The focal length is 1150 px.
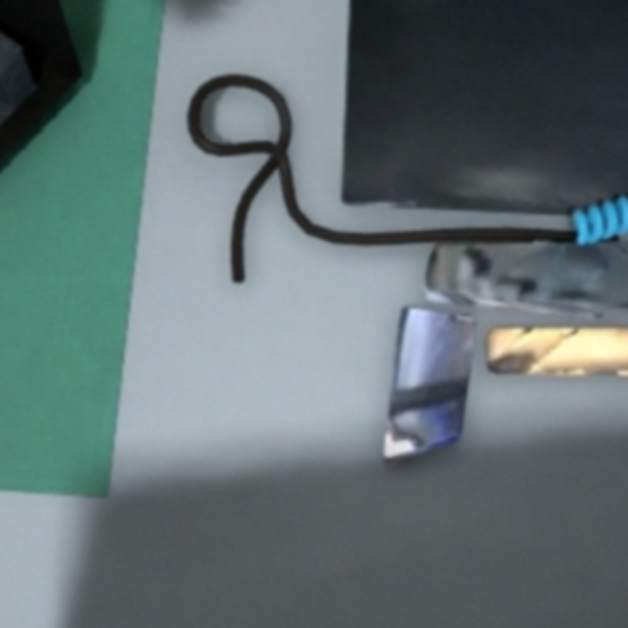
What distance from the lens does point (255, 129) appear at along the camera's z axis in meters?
0.46

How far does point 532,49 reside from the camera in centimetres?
34.7

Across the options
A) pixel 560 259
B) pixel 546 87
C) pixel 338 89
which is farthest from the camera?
pixel 338 89

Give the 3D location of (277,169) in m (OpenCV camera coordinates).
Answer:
(-0.014, -0.056, 0.453)

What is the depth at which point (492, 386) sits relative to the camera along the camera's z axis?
417 mm

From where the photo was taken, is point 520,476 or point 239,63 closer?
point 520,476

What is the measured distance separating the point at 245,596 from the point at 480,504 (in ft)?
0.29

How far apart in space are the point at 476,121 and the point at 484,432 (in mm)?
109

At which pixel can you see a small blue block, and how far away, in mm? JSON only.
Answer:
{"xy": [438, 370], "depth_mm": 411}

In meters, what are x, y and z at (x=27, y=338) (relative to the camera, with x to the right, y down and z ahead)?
(-0.106, 0.009, 0.423)

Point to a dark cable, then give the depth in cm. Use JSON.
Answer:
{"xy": [380, 237], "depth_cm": 43.1}

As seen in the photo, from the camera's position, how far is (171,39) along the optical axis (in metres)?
0.48

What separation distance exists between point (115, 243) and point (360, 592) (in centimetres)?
15.9

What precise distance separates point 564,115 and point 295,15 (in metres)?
0.15

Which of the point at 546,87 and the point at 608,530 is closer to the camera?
the point at 546,87

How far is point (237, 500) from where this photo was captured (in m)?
0.40

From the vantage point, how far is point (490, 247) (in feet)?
1.40

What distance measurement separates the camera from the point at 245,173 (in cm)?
45.2

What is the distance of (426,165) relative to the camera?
1.354 ft
